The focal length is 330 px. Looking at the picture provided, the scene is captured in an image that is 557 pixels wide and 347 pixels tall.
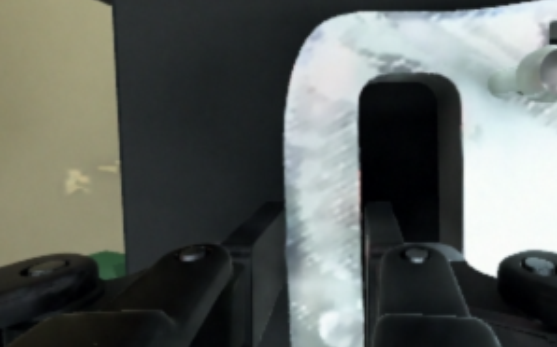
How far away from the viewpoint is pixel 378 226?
0.074m

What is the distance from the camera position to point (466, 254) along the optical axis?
0.274 ft

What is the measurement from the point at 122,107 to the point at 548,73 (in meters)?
0.143

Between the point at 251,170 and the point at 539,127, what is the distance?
10.0 centimetres

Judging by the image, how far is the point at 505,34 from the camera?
7.1 centimetres

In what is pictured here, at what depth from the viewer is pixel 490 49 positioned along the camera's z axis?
72 mm

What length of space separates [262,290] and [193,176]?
0.241 feet

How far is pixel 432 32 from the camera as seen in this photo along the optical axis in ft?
0.245

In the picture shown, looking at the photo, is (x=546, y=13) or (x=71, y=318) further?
(x=546, y=13)

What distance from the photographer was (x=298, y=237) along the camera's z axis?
91 millimetres

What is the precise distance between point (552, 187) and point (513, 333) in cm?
5.7

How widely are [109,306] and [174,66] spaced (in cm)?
10.6

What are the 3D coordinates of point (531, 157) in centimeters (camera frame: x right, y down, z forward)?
(6.9, -0.4, 7.5)

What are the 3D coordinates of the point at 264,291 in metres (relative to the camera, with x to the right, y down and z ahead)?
(-0.001, 0.025, 0.078)

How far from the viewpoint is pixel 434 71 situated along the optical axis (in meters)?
0.076

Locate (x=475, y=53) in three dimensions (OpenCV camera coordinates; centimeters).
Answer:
(5.2, -3.2, 7.3)

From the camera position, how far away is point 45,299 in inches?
2.22

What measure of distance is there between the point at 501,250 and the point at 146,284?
0.274 feet

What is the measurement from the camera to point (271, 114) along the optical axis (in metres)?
0.129
